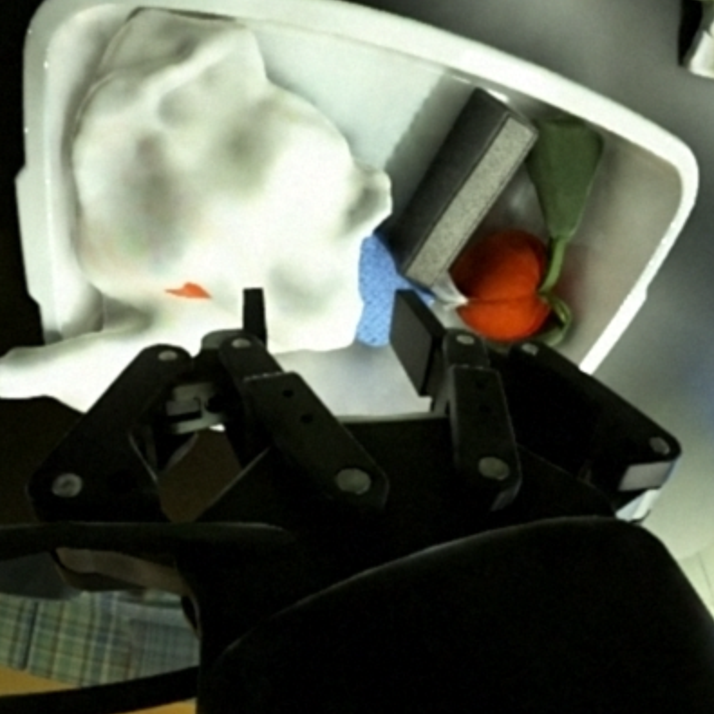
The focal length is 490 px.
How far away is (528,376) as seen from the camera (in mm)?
134

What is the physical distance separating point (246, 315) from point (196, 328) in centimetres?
15.1

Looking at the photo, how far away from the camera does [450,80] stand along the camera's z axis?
26.9 centimetres

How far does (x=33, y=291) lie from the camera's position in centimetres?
22.4

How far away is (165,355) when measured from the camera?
0.369ft

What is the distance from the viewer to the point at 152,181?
0.679 feet

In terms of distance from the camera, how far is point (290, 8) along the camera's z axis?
0.151 m

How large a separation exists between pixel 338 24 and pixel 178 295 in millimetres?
160

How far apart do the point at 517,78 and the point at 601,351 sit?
0.667 feet

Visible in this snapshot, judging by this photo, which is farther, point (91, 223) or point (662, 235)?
point (662, 235)

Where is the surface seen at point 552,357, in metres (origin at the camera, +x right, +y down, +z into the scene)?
(0.055, 0.001, 0.132)

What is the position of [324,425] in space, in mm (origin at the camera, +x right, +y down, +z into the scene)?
(-6, 13, 91)

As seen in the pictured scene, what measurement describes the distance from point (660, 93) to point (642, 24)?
0.057 m

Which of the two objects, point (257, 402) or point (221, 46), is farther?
point (221, 46)

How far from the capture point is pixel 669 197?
0.250 meters

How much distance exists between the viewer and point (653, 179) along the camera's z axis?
0.259 m

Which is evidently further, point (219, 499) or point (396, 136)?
point (396, 136)
